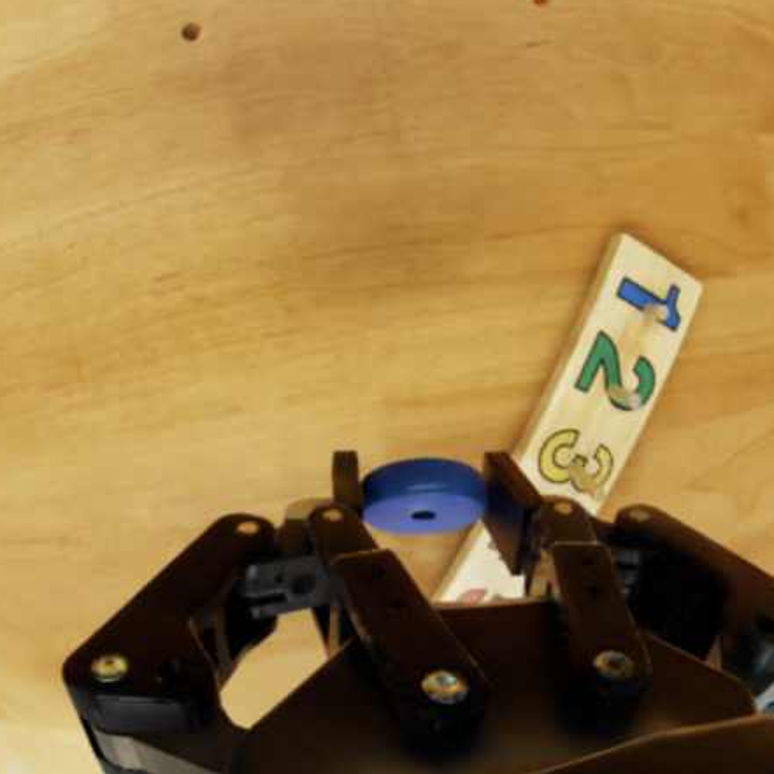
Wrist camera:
### How far must I push the gripper forward so the fingertips line up with the wooden peg board located at (566, 425), in centimetres? Return JSON.
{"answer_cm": 6.7}

### Operator check: the wooden peg board located at (566, 425) left or right of TCP? Return JSON.
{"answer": "right"}

